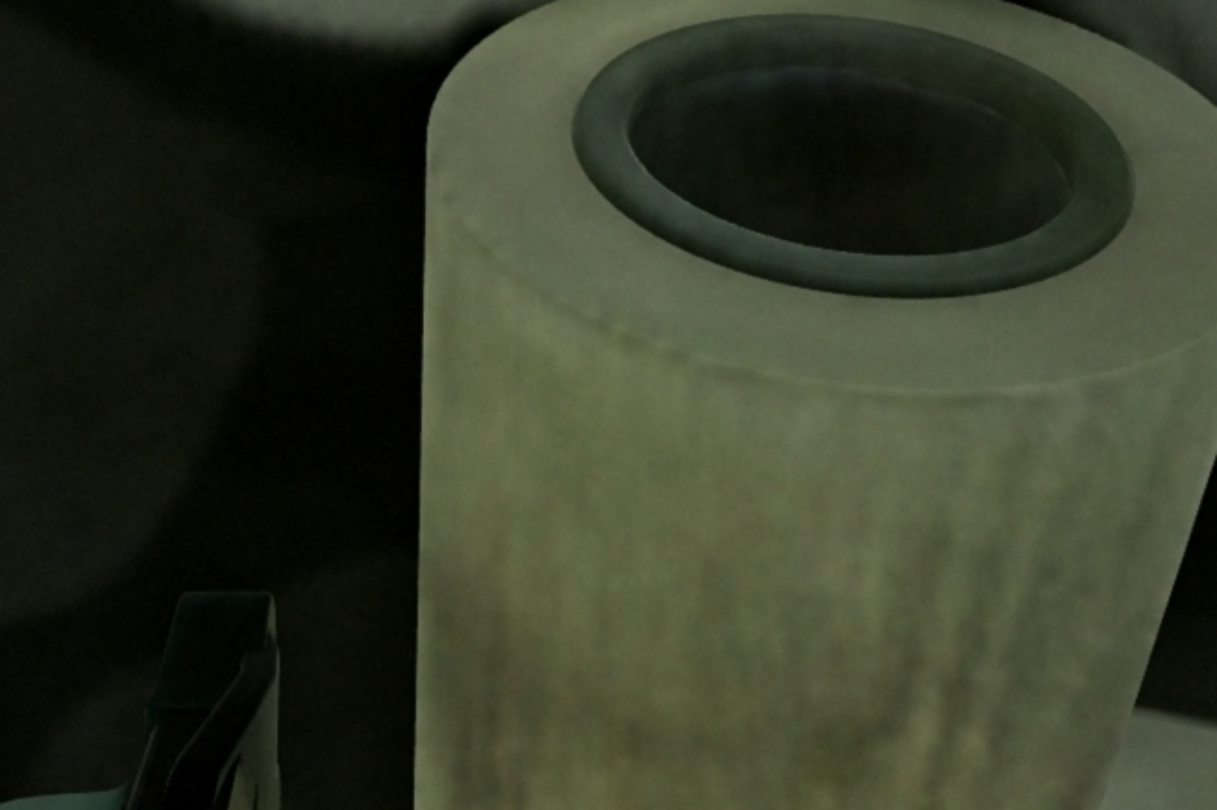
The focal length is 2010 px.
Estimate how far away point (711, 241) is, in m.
0.132
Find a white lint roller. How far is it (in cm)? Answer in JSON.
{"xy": [681, 526], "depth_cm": 13.1}
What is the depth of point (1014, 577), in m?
0.133
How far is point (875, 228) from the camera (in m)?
0.167
